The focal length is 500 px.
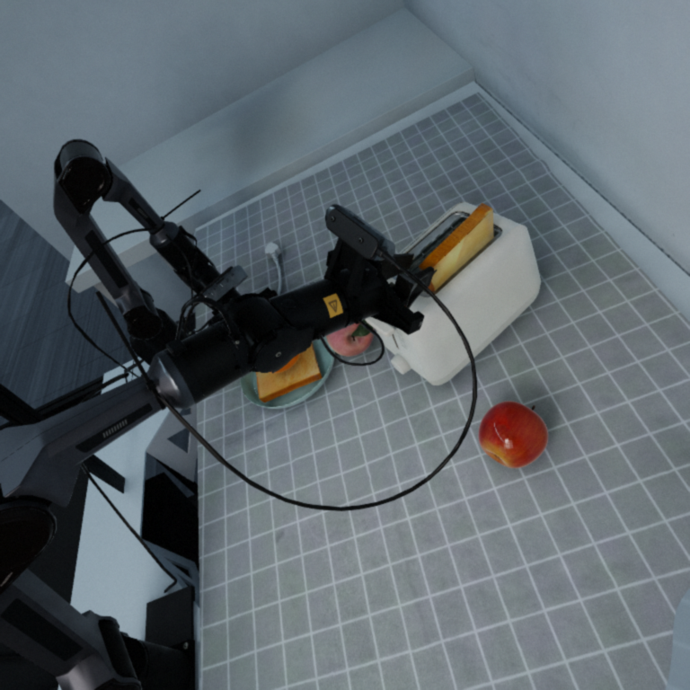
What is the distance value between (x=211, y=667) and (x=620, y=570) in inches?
19.81

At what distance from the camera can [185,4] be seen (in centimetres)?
147.5

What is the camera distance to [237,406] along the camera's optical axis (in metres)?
0.894

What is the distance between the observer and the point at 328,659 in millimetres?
594

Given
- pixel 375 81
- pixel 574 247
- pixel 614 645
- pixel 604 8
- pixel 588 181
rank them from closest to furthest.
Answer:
pixel 614 645, pixel 604 8, pixel 574 247, pixel 588 181, pixel 375 81

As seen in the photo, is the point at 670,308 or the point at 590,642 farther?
the point at 670,308

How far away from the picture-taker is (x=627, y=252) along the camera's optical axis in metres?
0.766

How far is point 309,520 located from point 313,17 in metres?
1.527

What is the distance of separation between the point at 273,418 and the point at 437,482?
30.6 centimetres

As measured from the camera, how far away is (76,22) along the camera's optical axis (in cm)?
145.1

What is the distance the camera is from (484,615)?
557 millimetres

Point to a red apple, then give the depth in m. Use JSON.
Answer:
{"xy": [521, 434], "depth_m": 0.588}

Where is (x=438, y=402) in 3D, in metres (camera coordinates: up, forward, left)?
(-0.085, 0.738, -0.137)

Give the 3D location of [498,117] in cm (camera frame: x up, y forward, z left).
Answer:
(49.6, 109.8, -33.3)

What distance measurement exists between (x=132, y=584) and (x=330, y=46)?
63.44 inches

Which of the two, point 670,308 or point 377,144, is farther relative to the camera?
point 377,144

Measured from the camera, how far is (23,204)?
1785 millimetres

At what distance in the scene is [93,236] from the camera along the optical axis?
2.713 ft
